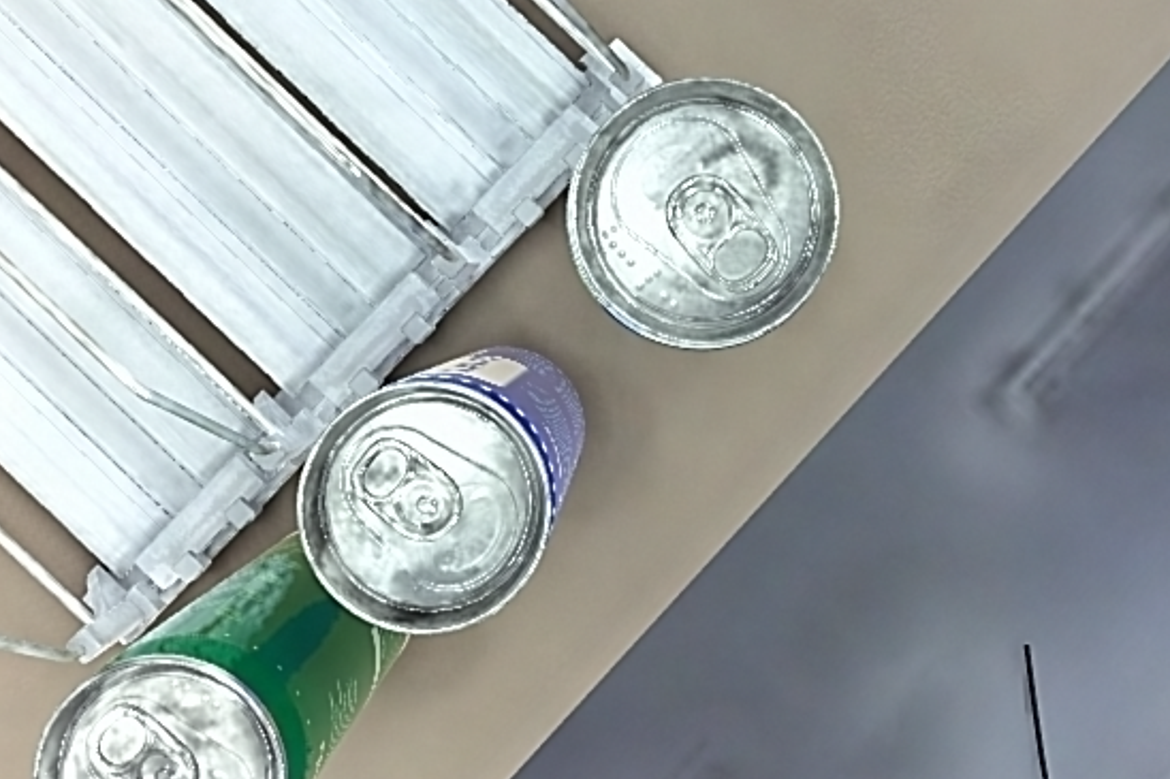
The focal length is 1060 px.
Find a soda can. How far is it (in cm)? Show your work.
Location: (697, 223)
Edge pixels: (606, 310), (800, 116)
Apparent span = sqrt((800 - 606)**2 + (310 - 116)**2) = 274 px
Physical span ~ 5.5 cm
Distance = focal length * physical span / apparent span = 1060 * 5.5 / 274 = 21.3 cm
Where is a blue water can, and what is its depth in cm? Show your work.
Location: (406, 517)
Edge pixels: (404, 378), (493, 612)
Apparent span = sqrt((493 - 404)**2 + (612 - 378)**2) = 250 px
Physical span ~ 5.1 cm
Distance = focal length * physical span / apparent span = 1060 * 5.1 / 250 = 21.6 cm
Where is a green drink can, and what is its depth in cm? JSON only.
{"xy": [244, 720], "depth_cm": 21.9}
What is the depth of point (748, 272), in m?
0.216
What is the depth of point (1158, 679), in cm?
125.2
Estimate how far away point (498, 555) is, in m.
0.220
